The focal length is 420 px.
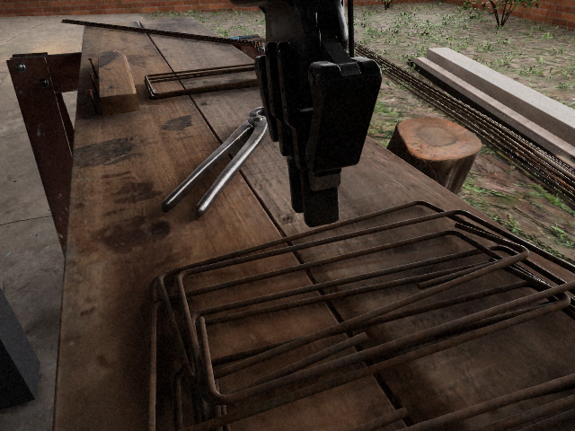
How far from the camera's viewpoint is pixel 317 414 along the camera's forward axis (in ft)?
0.635

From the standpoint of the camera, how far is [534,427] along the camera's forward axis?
0.181m

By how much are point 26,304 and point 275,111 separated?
4.329 feet

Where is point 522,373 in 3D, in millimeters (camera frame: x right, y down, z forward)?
(118, 79, 209)

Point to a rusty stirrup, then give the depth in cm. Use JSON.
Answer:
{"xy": [272, 383], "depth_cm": 17.3}

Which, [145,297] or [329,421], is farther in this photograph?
[145,297]

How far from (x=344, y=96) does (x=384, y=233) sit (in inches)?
6.05

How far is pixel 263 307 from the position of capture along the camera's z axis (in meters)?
0.252

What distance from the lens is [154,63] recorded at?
31.10 inches

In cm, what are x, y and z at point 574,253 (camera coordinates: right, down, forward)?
(104.4, 13.9, 151.8)

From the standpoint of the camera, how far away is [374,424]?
6.55 inches

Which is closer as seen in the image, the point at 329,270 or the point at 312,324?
the point at 312,324

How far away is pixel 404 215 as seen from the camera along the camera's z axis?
333 millimetres

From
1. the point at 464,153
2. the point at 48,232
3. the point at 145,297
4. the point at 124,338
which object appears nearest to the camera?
the point at 124,338

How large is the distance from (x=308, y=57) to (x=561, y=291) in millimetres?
177

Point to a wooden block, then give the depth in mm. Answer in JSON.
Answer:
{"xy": [111, 75], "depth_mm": 625}

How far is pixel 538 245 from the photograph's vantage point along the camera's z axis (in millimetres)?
1558

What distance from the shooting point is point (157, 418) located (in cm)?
19.4

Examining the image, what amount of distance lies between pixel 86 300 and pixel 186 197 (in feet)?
0.424
